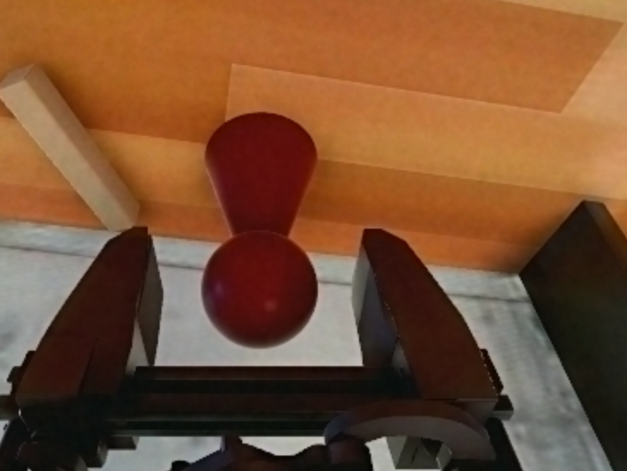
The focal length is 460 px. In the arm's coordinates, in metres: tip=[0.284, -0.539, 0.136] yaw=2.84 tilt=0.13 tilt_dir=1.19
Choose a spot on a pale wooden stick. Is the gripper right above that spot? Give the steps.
Pale wooden stick: at (103, 196)
Spot straight below the gripper: (259, 155)
Gap right in the picture ≈ -0.054 m
Gap up in the picture ≈ -0.009 m
Picture right, in the arm's axes = (cos(yaw), sin(yaw)) = (cos(2.84), sin(2.84)) = (-0.955, 0.297)
Picture up, in the arm's axes = (-sin(yaw), cos(yaw)) = (-0.297, -0.955)
Move = gap right · picture right + gap up · picture up = -0.054 · (-0.955, 0.297) + (-0.009) · (-0.297, -0.955) = (0.054, -0.007) m
Goal = tip + move = (0.284, -0.539) + (0.054, -0.007) = (0.338, -0.546) m
Length of the move = √(0.054² + (-0.007)²) = 0.054 m
Lined up (within 0.02 m)? 0.054 ≥ 0.02, so no
